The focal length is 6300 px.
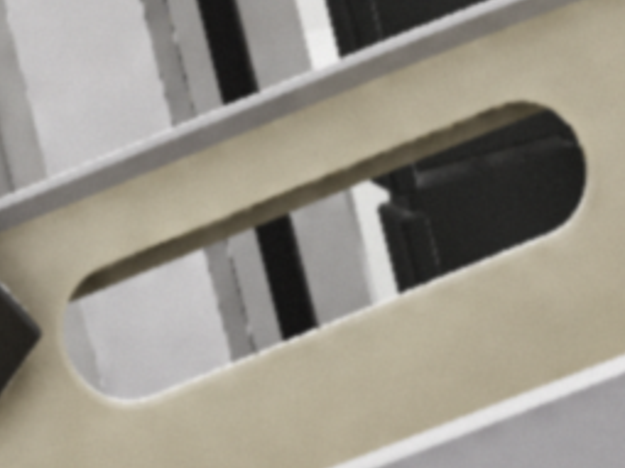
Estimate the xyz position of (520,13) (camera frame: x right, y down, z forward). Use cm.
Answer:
(3.2, -3.4, 97.9)

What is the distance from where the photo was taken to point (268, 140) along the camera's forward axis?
981mm

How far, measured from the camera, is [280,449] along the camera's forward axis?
980 millimetres

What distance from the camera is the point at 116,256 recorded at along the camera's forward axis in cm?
97.8

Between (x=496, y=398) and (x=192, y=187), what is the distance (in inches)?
2.27

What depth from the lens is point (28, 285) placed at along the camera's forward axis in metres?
0.977

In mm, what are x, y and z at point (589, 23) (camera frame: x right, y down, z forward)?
(43, -33, 981)

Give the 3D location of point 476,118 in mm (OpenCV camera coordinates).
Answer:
(26, -18, 988)

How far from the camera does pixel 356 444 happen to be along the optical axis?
98.1 cm

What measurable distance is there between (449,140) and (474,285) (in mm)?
23

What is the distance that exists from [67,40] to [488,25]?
368 mm

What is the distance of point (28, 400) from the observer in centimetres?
97.6

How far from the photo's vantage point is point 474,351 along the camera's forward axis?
98.2cm

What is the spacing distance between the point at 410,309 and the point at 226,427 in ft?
0.112

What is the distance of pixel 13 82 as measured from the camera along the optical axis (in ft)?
4.083

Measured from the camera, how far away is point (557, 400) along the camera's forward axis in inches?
24.56
